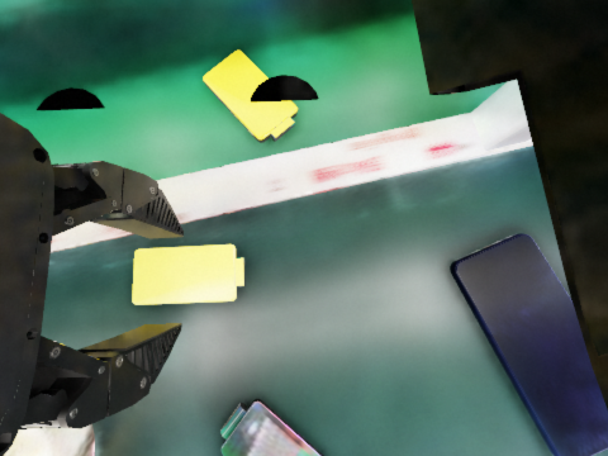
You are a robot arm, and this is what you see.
- does the white rail at pixel <424, 138> exceed 500mm in distance from the camera
(yes/no)
= No.
- How far apart are the white rail at pixel <424, 138> and the point at <36, 435> in real space, point to point? (in millimetres) Just the number.
= 393
- The point at <599, 324> — depth? (in millimetres) Just the number.
= 13
- Compare the depth of the point at <74, 24> and the point at <36, 435>. Which is farther?
= point at <74, 24>
- The point at <67, 176> is how far from the camera? (in millimetres) Just the number.
= 87
- Could you estimate how far the point at <288, 157> is from the camera? (in millimetres) Just the number.
= 245
- How far into the scene is the point at <133, 15>, counting from the camera? (in millimetres) Just the number.
= 264
- The point at <262, 310>: more than 430mm from the lens or not? (yes/no)
= No.
